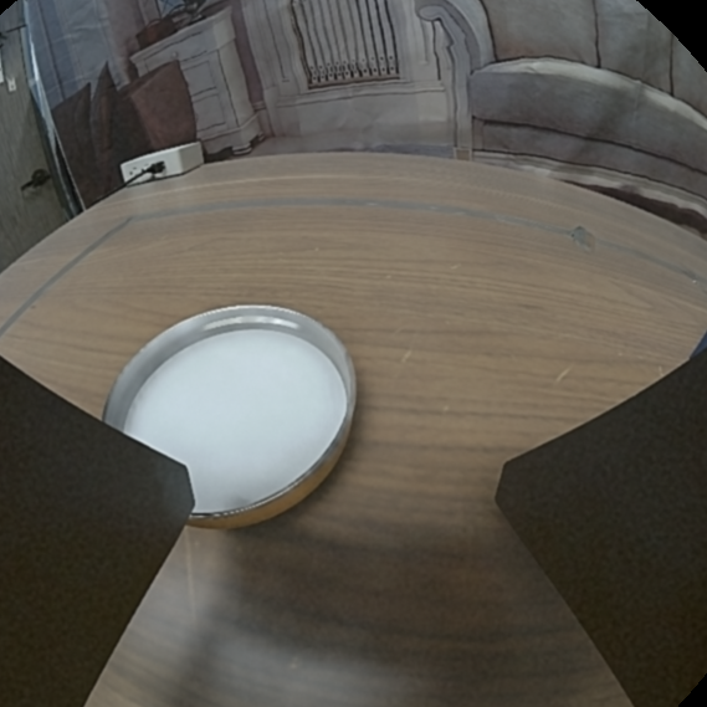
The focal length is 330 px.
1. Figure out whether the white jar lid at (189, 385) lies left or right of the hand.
left
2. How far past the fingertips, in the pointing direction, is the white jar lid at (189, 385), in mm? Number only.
52
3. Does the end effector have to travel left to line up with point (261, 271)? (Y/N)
Y
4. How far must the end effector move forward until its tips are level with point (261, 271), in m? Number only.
0.127
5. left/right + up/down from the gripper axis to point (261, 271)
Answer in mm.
left by 42, up by 50
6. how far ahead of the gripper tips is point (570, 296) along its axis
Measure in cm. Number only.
9.8
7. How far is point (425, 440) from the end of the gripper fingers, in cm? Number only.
3.9
